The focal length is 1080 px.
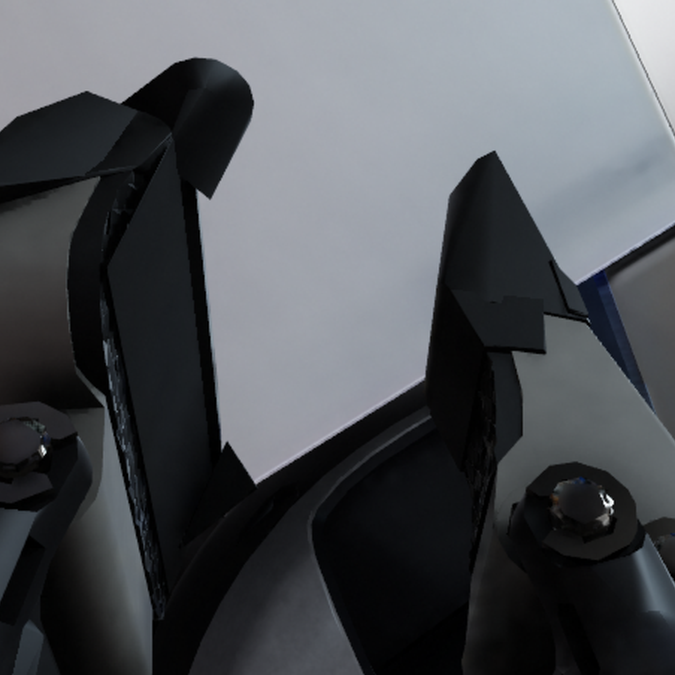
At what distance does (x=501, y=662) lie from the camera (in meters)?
0.100

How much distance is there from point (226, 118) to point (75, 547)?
4.0 centimetres

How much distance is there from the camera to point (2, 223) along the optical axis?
87mm

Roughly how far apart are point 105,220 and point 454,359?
0.043m

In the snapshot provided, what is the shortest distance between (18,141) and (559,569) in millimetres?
55

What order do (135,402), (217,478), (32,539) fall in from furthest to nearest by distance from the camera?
(217,478)
(135,402)
(32,539)

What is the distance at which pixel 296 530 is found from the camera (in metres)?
0.817

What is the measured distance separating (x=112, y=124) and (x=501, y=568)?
0.050 metres

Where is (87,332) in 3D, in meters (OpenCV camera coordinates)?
(-0.020, 0.000, 0.086)

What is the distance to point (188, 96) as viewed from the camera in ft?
0.312

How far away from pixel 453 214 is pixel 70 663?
6.1 cm

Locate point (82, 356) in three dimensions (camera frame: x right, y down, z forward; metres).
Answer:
(-0.020, 0.001, 0.087)

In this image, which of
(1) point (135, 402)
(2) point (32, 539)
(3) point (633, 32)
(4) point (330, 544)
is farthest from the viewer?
(4) point (330, 544)

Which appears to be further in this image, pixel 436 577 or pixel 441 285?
pixel 436 577

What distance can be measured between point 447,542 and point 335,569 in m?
0.105

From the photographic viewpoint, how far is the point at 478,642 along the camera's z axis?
102 millimetres

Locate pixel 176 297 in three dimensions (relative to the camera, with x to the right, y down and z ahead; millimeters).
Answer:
(-16, -4, 106)

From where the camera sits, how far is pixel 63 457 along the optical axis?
80 mm

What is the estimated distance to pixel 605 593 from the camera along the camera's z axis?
8.0 centimetres

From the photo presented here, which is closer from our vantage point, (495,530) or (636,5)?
(495,530)

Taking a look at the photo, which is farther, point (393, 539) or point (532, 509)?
point (393, 539)

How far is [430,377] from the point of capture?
0.125m

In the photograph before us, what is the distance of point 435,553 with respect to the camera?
36.29 inches
